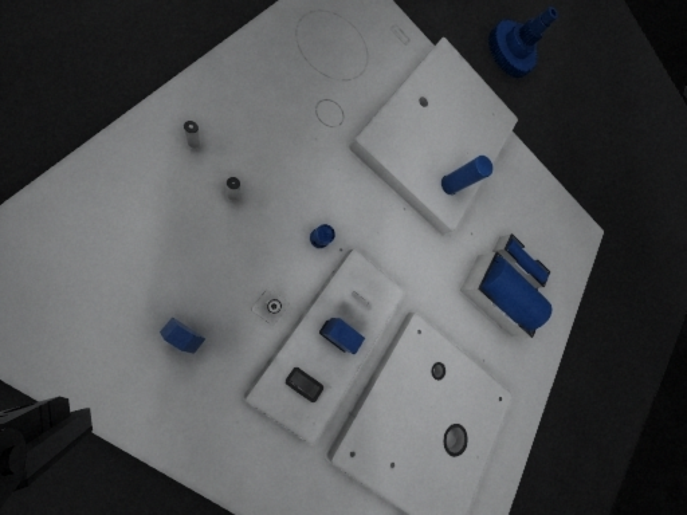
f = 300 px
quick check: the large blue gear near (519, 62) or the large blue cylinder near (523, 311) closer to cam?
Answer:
the large blue cylinder
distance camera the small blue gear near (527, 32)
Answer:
around 0.307 metres
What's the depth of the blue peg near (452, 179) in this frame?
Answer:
around 0.232 metres
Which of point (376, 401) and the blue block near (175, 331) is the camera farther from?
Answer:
point (376, 401)
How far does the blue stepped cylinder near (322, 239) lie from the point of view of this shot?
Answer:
around 0.199 metres
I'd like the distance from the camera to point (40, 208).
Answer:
around 0.158 metres
